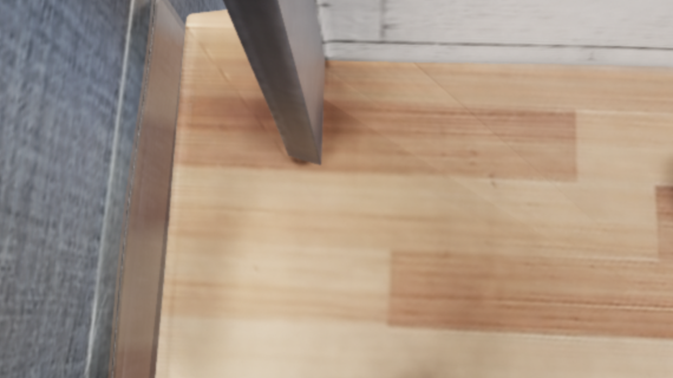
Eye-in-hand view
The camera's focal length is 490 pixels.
[INFO] the spot at pixel [242, 113] range from camera (inches): 8.3
[INFO] d(the spot at pixel [511, 214], the spot at pixel [498, 109]) (inches): 1.7
[INFO] the spot at pixel [377, 293] depth (inches): 7.4
